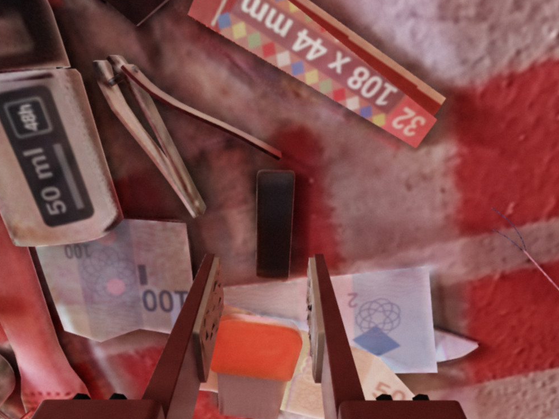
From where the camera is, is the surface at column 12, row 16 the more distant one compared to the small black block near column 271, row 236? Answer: Nope
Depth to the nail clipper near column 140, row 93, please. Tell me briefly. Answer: That's 145 millimeters.
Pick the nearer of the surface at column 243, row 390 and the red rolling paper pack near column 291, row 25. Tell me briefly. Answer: The red rolling paper pack near column 291, row 25, I think.
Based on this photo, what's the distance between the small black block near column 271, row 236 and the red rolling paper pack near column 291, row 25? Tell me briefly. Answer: 90 millimeters or so.
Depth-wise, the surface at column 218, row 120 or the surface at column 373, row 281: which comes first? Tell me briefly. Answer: The surface at column 218, row 120 is the nearer one.
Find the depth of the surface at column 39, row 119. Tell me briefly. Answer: Roughly 127 millimeters from the viewpoint.
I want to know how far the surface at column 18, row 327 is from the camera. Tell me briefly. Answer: 187 millimeters or so.
